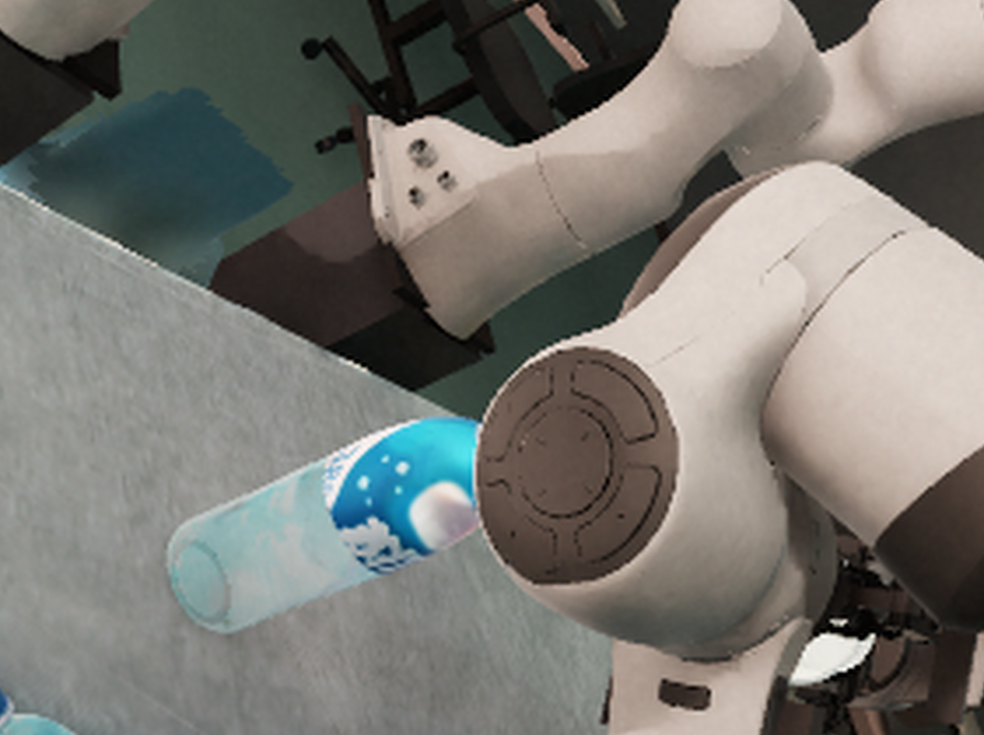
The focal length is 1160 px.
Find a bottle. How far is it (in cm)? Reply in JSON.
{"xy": [253, 540], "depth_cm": 50.9}
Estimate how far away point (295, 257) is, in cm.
103.4
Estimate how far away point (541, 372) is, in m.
0.34
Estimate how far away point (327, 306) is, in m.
0.99
